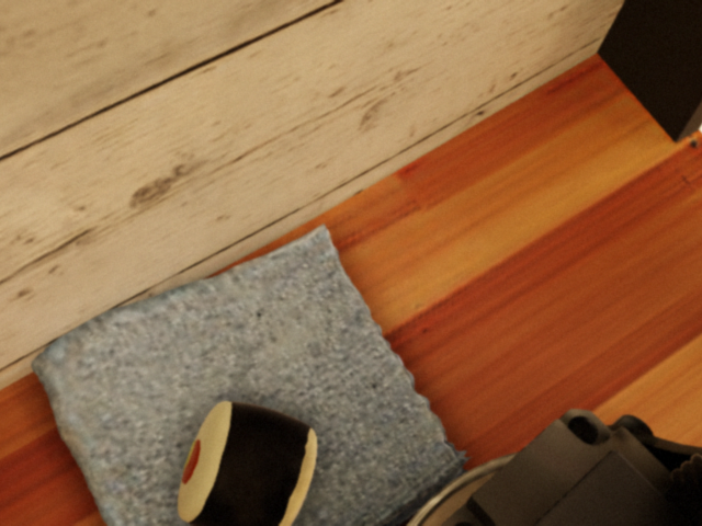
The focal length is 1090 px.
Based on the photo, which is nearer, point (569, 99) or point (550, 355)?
point (550, 355)

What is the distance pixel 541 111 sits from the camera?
15.90 inches

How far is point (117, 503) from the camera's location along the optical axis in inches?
12.35

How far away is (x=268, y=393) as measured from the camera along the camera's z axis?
13.03 inches

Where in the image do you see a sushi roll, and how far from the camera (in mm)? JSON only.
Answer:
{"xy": [228, 471], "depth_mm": 288}

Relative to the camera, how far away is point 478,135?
15.58 inches

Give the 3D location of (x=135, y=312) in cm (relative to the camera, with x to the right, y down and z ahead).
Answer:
(-6.6, 1.5, 33.5)

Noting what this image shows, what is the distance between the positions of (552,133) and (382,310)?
9.8 centimetres

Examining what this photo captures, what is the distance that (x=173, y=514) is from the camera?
31.4cm

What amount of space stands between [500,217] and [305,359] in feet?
0.304

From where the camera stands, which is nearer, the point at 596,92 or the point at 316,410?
the point at 316,410

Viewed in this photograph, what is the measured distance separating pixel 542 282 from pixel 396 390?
0.071 metres

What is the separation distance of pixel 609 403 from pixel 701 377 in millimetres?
35

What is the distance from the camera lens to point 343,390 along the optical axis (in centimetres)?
33.5

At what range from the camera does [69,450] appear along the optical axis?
329 mm

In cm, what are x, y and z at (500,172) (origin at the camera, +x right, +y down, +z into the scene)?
(5.4, -3.2, 39.0)

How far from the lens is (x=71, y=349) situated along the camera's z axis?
0.327 m

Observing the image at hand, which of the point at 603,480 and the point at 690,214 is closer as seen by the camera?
the point at 603,480
